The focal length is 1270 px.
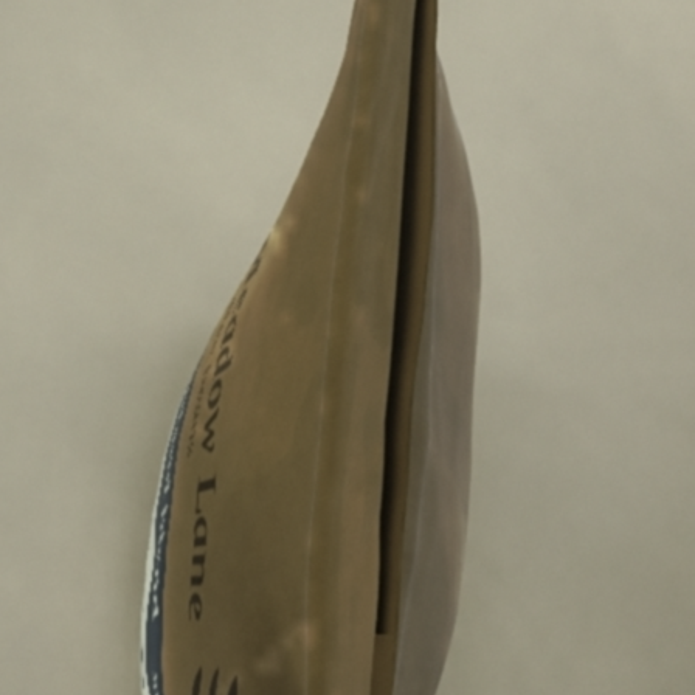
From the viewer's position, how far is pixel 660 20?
0.327 meters

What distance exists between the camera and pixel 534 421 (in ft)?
0.943

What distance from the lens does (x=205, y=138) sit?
293 mm

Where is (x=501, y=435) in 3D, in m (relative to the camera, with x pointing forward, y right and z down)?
(0.285, 0.035, 0.020)

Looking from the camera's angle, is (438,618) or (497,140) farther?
(497,140)

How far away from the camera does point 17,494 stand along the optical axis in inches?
10.33

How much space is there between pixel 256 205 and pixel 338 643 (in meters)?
0.180

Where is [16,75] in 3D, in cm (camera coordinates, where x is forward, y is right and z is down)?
(28.9, -7.3, -6.1)

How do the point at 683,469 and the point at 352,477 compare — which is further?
the point at 683,469

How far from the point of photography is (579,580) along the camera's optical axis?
10.96 inches

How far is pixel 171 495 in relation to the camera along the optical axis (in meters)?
0.209

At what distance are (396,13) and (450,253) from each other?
0.034 metres

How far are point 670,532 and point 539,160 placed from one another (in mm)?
94

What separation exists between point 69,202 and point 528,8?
12.5 cm

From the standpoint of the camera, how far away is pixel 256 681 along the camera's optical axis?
15.2 cm

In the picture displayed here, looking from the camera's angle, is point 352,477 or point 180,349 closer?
point 352,477

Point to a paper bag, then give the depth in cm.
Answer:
(262,467), 16.2 cm

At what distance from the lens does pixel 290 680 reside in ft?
0.455
